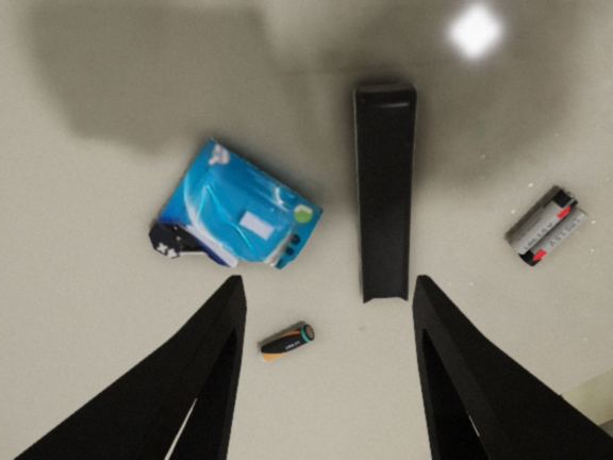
Q1. The black battery cover at column 375, row 134 — depth?
A1. ~241 millimeters

Q2. Camera distance of the blue packet at column 281, row 220?
A2. ~277 millimeters

Q3. Range to the gray battery at column 552, row 206?
A3. ~267 millimeters

Q4. What is the range offset of the point at column 176, row 297 behind the point at column 151, row 357?
A4. ~255 millimeters

Q5. camera distance: the point at column 40, row 116 less than the point at column 78, row 332?
A5. yes

